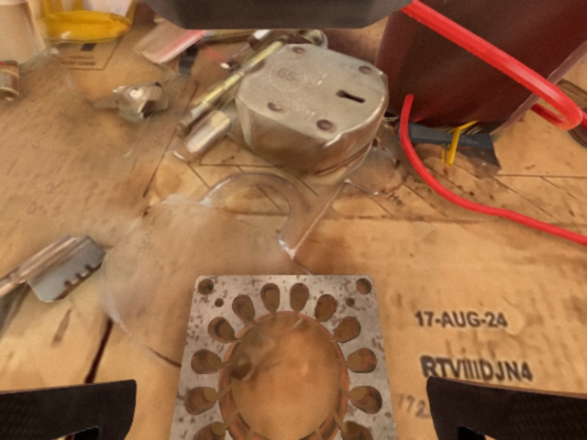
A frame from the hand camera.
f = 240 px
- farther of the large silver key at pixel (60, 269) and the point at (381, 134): the point at (381, 134)
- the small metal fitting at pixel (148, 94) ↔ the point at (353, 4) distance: 0.17 metres
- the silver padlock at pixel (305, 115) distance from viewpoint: 0.12 metres
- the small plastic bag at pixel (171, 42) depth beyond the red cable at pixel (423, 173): 0.06 metres
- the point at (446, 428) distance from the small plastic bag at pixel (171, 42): 0.27 metres
